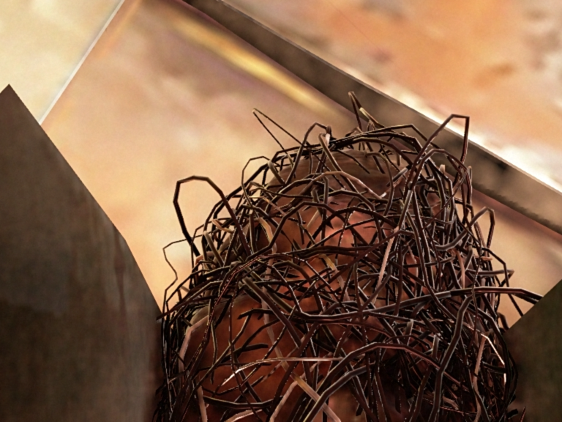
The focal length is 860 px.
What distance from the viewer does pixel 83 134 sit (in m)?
0.128

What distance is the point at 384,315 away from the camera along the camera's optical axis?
0.230 ft

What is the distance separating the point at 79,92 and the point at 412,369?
0.256 feet

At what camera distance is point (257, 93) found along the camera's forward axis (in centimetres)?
12.9

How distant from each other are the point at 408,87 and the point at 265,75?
22 mm

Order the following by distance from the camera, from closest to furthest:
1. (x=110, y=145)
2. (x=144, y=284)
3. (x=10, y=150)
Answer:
(x=10, y=150) → (x=144, y=284) → (x=110, y=145)

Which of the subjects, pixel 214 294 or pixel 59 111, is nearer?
pixel 214 294

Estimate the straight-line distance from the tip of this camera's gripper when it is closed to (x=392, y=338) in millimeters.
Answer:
14

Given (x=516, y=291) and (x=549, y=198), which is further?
(x=549, y=198)

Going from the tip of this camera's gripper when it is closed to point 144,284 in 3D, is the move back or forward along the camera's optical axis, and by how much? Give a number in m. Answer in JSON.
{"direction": "back", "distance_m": 0.017}

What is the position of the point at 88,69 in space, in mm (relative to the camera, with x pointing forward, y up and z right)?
(130, 22, -29)

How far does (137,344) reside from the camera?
0.207 feet

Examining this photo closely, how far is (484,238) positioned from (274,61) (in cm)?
4.1

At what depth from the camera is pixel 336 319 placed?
6.8 cm

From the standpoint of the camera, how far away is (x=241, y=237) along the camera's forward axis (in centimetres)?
8.1

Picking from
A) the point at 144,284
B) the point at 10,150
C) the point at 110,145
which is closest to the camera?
the point at 10,150

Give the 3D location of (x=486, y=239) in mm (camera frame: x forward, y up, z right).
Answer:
(126, -4, 30)

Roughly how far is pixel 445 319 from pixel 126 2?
8.1 cm

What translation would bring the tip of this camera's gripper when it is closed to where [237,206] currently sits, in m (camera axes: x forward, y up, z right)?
(0.011, 0.010, -0.009)

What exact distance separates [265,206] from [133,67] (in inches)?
2.15

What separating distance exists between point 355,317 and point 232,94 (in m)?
0.067

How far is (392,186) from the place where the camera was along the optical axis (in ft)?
0.267

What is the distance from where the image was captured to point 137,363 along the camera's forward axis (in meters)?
0.063

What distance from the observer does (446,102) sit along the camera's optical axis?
0.129m

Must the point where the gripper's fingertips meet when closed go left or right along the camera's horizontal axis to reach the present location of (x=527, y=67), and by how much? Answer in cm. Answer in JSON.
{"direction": "right", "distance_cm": 3.3}

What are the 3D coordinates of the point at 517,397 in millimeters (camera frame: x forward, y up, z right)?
(78, -17, 21)

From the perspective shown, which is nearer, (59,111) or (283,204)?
(283,204)
